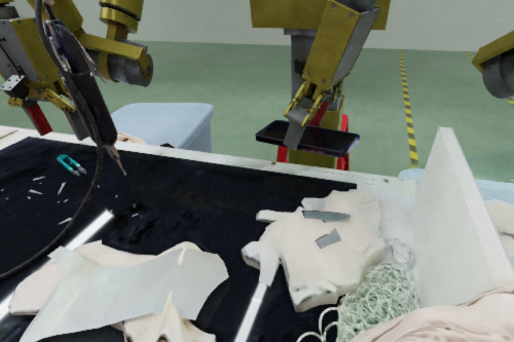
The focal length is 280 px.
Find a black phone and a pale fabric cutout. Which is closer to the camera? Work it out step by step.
Black phone: pixel (325, 142), depth ≈ 44.4 cm
Pale fabric cutout: pixel (101, 301), depth ≈ 32.1 cm
Compare the depths: 32.1 < 44.4
Closer to the camera: pale fabric cutout
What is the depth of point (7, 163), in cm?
60.0
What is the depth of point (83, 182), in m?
0.539
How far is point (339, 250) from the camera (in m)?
0.372
